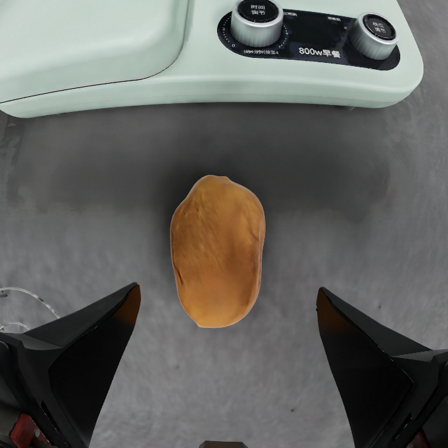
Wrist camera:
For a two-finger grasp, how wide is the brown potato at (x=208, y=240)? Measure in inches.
2.0 inches.
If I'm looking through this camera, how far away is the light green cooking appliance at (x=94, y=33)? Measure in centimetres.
13.2 centimetres.
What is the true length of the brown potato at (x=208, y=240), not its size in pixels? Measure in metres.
0.086 metres.
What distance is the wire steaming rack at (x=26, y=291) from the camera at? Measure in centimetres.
15.7 centimetres.
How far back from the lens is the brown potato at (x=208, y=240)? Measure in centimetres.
15.8 centimetres.
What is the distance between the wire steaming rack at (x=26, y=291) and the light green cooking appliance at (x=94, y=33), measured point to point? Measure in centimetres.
17.0 centimetres.
